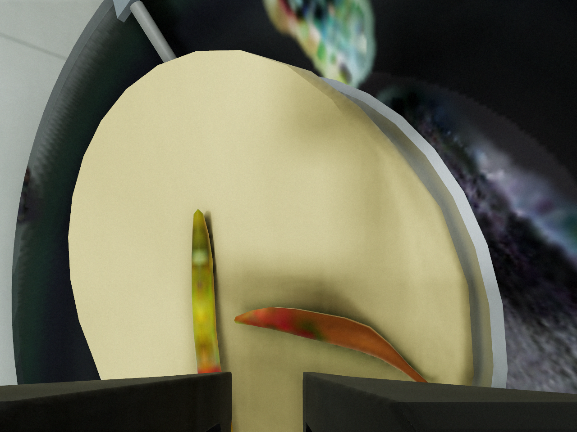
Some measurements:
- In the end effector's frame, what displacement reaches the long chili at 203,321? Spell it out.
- Left by two centimetres / up by two centimetres / forward by two centimetres.
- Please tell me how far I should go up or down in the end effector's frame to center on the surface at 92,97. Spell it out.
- Up by twelve centimetres.
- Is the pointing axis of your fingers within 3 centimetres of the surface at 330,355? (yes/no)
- Yes.
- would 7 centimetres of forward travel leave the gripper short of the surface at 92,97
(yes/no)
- Yes.
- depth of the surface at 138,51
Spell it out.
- Eighteen centimetres.
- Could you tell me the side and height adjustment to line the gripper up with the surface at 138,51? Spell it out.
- Left by seven centimetres / up by fourteen centimetres.
